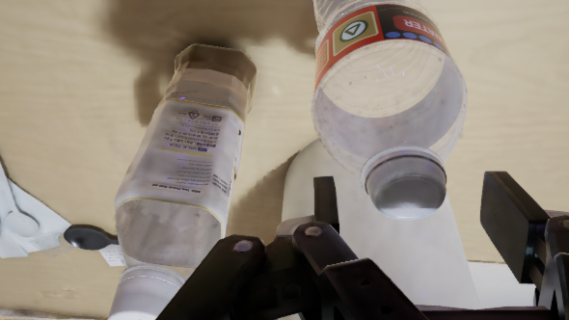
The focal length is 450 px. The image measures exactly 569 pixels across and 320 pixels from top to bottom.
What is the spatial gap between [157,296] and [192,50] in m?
0.194

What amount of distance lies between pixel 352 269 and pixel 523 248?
62 mm

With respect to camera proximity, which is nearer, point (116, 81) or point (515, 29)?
point (515, 29)

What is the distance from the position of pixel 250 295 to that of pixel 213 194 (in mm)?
119

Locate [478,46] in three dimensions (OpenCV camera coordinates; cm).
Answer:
(14.7, -8.6, 33.5)

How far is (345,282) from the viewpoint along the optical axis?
0.092 metres

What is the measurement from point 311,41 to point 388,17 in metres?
0.149

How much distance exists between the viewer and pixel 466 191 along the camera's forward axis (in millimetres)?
437

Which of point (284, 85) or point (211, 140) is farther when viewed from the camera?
point (284, 85)

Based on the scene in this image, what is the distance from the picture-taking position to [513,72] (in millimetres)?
348

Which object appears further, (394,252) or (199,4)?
(199,4)

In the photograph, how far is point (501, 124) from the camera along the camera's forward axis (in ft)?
1.253

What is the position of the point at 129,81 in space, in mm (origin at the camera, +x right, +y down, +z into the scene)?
(-128, -65, 372)

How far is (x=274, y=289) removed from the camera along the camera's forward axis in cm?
11.8

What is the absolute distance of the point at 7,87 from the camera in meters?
0.382

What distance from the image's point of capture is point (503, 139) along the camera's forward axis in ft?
1.287

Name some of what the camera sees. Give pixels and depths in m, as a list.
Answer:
- clear bottle (385,95): 0.169 m
- black plastic spoon (94,241): 0.512 m
- white plastic spoon (26,223): 0.495 m

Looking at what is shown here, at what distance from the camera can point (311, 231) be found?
0.390 feet
